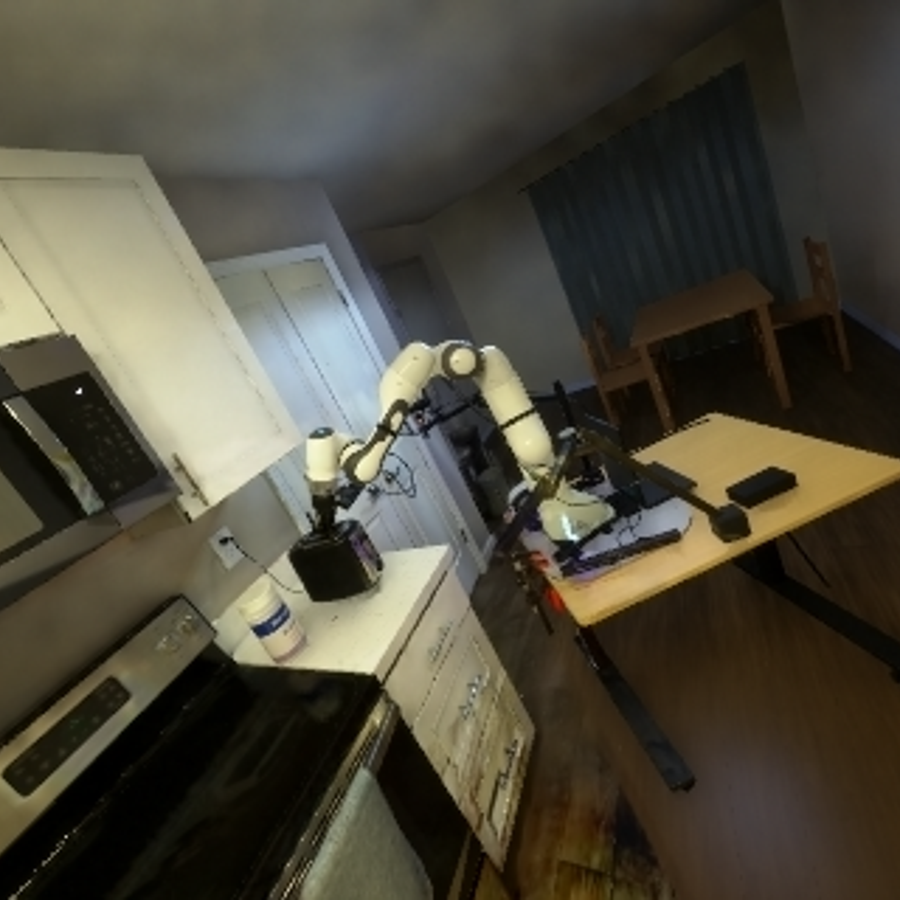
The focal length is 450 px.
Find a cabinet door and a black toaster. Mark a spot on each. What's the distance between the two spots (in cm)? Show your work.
Cabinet door: at (189, 397), depth ≈ 120.8 cm
Black toaster: at (330, 575), depth ≈ 132.6 cm
Offset across the image ≈ 61.6 cm
Depth offset = 132.6 - 120.8 = 11.8 cm
Straight-line distance = √(offset across the image² + depth offset²) = √(61.6² + 11.8²) = 62.7 cm
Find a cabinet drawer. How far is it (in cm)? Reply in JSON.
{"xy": [459, 682], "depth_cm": 135.1}
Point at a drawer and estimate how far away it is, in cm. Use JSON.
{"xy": [490, 797], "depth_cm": 133.8}
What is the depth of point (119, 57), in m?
1.091
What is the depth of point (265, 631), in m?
1.214
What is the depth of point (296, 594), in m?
1.610
